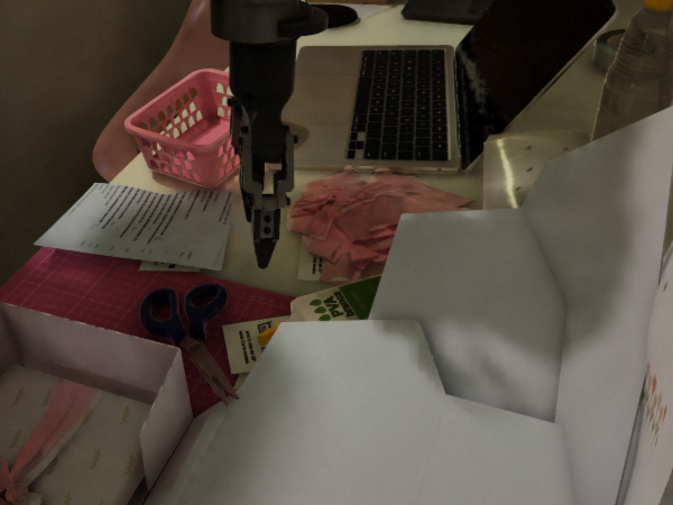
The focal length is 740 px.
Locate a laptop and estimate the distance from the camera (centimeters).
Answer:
(420, 127), 88.6 centimeters

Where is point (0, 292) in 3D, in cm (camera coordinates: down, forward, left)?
(3.8, 68.8, 32.3)

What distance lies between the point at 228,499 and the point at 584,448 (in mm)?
205

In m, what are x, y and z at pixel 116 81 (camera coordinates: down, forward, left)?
(-0.375, 1.585, 0.484)

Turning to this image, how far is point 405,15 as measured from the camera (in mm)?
1142

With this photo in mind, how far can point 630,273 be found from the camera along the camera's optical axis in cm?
45.5

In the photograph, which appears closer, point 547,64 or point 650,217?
point 650,217

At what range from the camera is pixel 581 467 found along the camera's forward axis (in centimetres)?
41.5

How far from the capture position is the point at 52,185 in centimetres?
146.4

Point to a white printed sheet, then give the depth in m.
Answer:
[108, 231], 0.742 m

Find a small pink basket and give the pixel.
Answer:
(210, 163)

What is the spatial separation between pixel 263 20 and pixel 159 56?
132.2 centimetres

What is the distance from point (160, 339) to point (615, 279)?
369mm

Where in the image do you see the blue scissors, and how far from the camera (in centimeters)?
(169,329), 60.3 centimeters

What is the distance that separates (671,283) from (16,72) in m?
1.222

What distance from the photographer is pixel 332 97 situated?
0.952 meters

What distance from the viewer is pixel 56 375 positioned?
601mm

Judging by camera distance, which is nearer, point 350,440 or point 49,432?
point 350,440

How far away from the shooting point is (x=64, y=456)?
0.516m

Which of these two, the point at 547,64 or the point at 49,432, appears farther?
the point at 547,64

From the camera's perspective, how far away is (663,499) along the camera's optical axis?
14.87 inches
